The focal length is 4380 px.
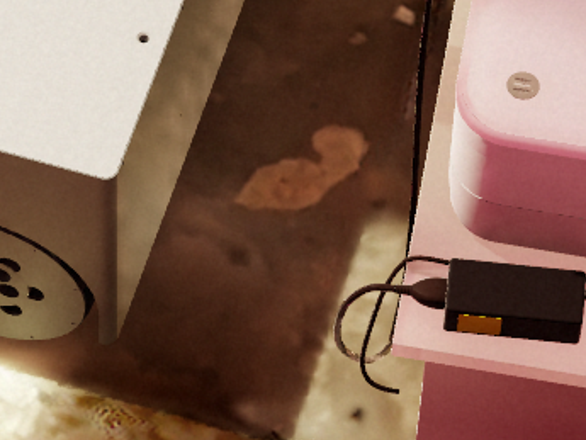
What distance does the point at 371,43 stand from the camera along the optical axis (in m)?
4.076

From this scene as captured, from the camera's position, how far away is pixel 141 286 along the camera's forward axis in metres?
3.925

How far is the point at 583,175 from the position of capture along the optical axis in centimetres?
299.1

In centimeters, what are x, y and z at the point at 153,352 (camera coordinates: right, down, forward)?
(-12.4, 11.8, 388.9)

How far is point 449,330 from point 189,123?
0.889m

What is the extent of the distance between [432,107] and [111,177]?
521mm

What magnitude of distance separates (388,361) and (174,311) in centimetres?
19.7

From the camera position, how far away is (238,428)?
3.850 metres

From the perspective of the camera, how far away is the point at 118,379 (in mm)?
3873

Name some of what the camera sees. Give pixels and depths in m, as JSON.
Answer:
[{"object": "black power adapter", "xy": [529, 293], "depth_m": 3.040}]

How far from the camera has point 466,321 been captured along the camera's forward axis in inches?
119.73

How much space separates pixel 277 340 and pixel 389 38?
346 millimetres

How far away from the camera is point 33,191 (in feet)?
11.976

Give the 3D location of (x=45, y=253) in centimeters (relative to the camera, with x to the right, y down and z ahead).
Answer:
(-21.2, 2.9, 373.6)

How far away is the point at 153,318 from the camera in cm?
390.8
